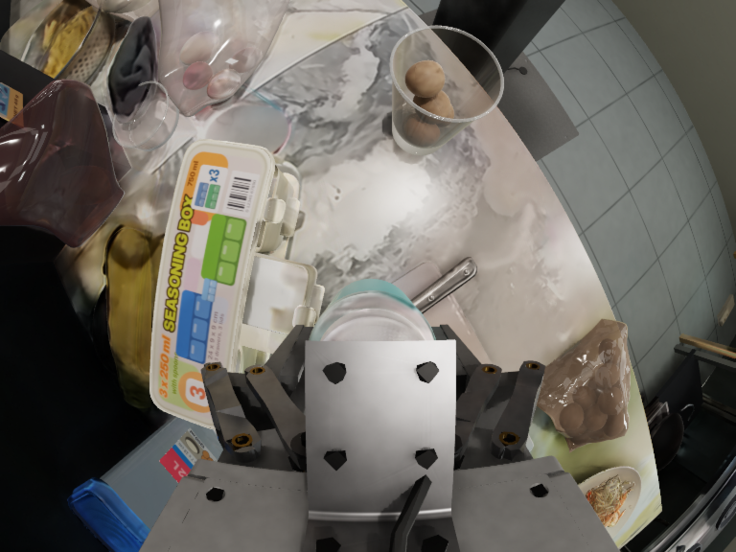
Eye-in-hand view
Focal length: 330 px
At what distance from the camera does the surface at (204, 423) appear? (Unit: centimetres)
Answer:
25.6 centimetres
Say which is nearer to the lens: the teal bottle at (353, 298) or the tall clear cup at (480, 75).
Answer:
the teal bottle
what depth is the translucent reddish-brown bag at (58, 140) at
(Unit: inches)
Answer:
6.6 inches
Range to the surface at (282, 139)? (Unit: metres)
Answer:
0.329 metres
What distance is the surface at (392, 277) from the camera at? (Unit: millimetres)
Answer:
342 millimetres
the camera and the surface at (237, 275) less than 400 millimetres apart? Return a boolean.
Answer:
true
